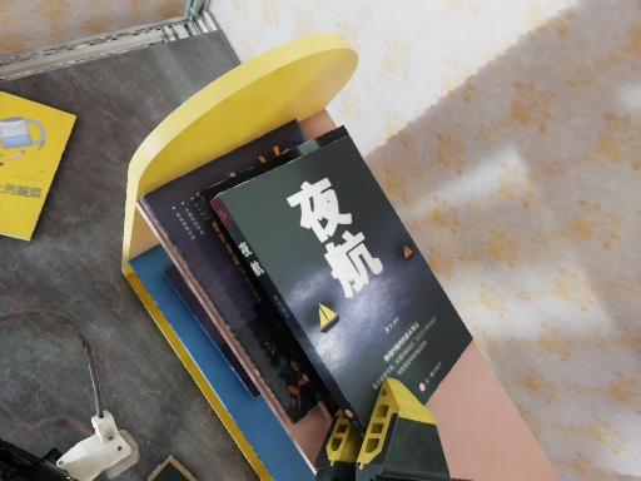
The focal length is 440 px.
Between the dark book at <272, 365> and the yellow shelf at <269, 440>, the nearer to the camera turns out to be the dark book.
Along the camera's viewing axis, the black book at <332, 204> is 343 mm out.
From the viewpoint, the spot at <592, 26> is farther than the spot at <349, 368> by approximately 83 mm.
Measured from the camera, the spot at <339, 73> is 345 mm away.
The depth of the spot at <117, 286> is 687 mm.
